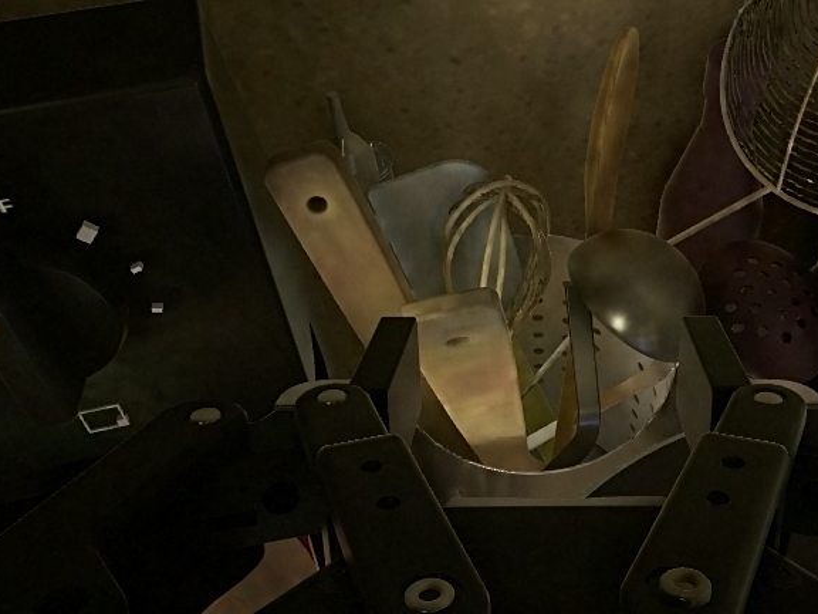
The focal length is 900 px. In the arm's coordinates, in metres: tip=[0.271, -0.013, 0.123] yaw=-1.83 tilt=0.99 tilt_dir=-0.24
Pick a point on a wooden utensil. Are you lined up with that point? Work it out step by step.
Wooden utensil: at (369, 280)
Going straight down, the gripper lands at: (550, 555)
Offset right in the picture ≈ -0.064 m
Offset up in the picture ≈ 0.092 m
Picture right, in the arm's axes = (cos(yaw), sin(yaw)) = (cos(-1.83), sin(-1.83)) = (-0.256, -0.967)
Picture up, in the arm's axes = (-sin(yaw), cos(yaw)) = (0.967, -0.256)
Move = offset right · picture right + offset up · picture up = -0.064 · (-0.256, -0.967) + 0.092 · (0.967, -0.256) = (0.105, 0.038) m
Goal = tip + move = (0.271, -0.013) + (0.105, 0.038) = (0.376, 0.025) m
Length of the move = √(0.105² + 0.038²) = 0.112 m
Lined up (within 0.02 m)? 0.112 ≥ 0.02, so no
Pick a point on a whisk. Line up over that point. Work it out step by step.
Whisk: at (540, 246)
Going straight down, the gripper lands at: (550, 555)
Offset right in the picture ≈ -0.003 m
Offset up in the picture ≈ 0.122 m
Picture right, in the arm's axes = (cos(yaw), sin(yaw)) = (cos(-1.83), sin(-1.83)) = (-0.256, -0.967)
Picture up, in the arm's axes = (-sin(yaw), cos(yaw)) = (0.967, -0.256)
Move = offset right · picture right + offset up · picture up = -0.003 · (-0.256, -0.967) + 0.122 · (0.967, -0.256) = (0.119, -0.028) m
Goal = tip + move = (0.271, -0.013) + (0.119, -0.028) = (0.390, -0.041) m
Length of the move = √(0.119² + (-0.028)²) = 0.122 m
Already lined up (within 0.02 m)? 0.122 ≥ 0.02, so no
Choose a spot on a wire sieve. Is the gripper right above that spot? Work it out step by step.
Wire sieve: at (699, 226)
Going straight down, the gripper lands at: (550, 555)
Offset right in the picture ≈ 0.061 m
Offset up in the picture ≈ 0.137 m
Picture right, in the arm's axes = (cos(yaw), sin(yaw)) = (cos(-1.83), sin(-1.83)) = (-0.256, -0.967)
Picture up, in the arm's axes = (-sin(yaw), cos(yaw)) = (0.967, -0.256)
Move = offset right · picture right + offset up · picture up = 0.061 · (-0.256, -0.967) + 0.137 · (0.967, -0.256) = (0.117, -0.094) m
Goal = tip + move = (0.271, -0.013) + (0.117, -0.094) = (0.388, -0.107) m
Length of the move = √(0.117² + (-0.094)²) = 0.150 m
Lined up (within 0.02 m)? 0.150 ≥ 0.02, so no
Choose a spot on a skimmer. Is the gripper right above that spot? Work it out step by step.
Skimmer: at (800, 361)
Going straight down, the gripper lands at: (550, 555)
Offset right in the picture ≈ 0.096 m
Offset up in the picture ≈ 0.083 m
Picture right, in the arm's axes = (cos(yaw), sin(yaw)) = (cos(-1.83), sin(-1.83)) = (-0.256, -0.967)
Picture up, in the arm's axes = (-sin(yaw), cos(yaw)) = (0.967, -0.256)
Move = offset right · picture right + offset up · picture up = 0.096 · (-0.256, -0.967) + 0.083 · (0.967, -0.256) = (0.056, -0.114) m
Goal = tip + move = (0.271, -0.013) + (0.056, -0.114) = (0.327, -0.127) m
Length of the move = √(0.056² + (-0.114)²) = 0.127 m
Lined up (within 0.02 m)? 0.127 ≥ 0.02, so no
